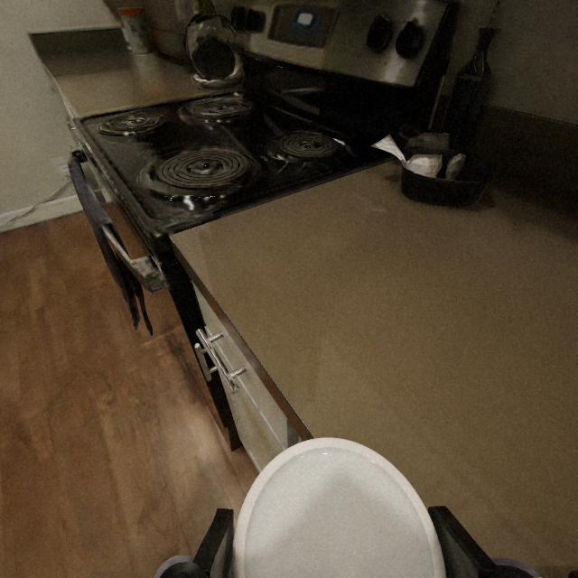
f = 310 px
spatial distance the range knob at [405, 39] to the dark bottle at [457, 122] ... 18.2 cm.
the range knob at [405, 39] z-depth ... 57.6 cm.
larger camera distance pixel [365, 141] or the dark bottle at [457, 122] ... Pixel [365, 141].
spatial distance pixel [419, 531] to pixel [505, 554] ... 14.8 cm.
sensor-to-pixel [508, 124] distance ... 58.6 cm.
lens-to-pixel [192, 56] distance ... 110.9 cm.
